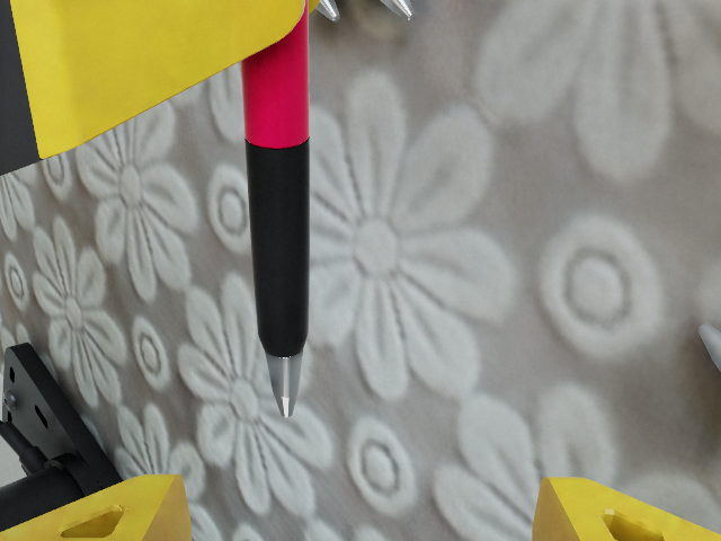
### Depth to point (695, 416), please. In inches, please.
The distance between the lens and point (695, 416) is 6.9 in.

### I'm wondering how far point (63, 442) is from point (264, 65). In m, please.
Point (264, 65) and point (63, 442) are 0.345 m apart.

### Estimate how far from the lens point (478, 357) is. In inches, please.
Point (478, 357) sits 8.5 in from the camera.

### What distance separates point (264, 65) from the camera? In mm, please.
Seen from the camera, point (264, 65) lies at a depth of 122 mm.

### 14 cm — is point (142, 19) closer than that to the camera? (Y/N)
Y

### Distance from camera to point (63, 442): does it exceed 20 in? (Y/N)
N

